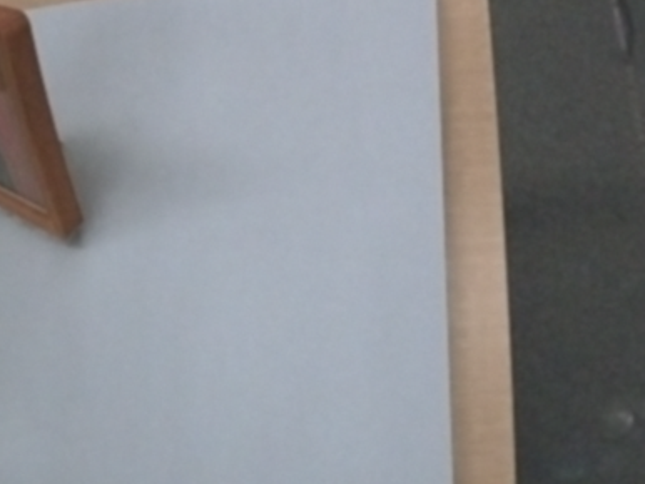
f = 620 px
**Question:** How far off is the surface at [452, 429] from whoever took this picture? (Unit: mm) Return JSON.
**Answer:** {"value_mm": 369}

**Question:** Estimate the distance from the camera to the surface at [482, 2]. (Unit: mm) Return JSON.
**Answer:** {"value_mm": 460}

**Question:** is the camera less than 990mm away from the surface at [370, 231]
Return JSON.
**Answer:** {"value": true}

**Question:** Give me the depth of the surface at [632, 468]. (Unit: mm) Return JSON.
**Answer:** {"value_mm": 825}

